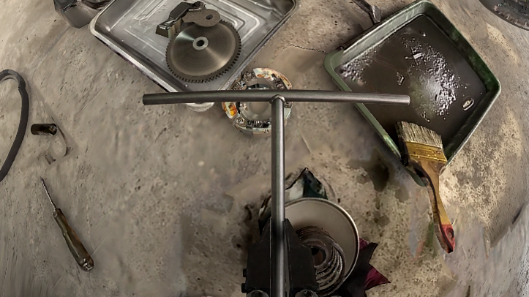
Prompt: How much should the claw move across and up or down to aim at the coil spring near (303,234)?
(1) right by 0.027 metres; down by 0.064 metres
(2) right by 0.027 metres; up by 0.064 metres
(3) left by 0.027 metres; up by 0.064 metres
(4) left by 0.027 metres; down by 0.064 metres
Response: 1

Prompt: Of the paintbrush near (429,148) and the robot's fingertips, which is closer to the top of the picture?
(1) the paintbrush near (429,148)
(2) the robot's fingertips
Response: 1

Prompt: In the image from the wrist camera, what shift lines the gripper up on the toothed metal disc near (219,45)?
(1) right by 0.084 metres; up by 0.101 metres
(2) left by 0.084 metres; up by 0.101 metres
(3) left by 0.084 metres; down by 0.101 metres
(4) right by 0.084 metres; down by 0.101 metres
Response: 2

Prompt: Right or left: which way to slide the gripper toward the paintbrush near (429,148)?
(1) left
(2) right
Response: 2

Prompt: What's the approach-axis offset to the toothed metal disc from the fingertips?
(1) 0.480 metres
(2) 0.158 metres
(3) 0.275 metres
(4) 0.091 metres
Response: 3

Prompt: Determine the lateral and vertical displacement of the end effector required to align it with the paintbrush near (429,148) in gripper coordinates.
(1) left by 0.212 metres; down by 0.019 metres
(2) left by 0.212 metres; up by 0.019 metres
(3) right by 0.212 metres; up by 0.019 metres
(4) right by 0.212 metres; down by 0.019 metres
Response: 4

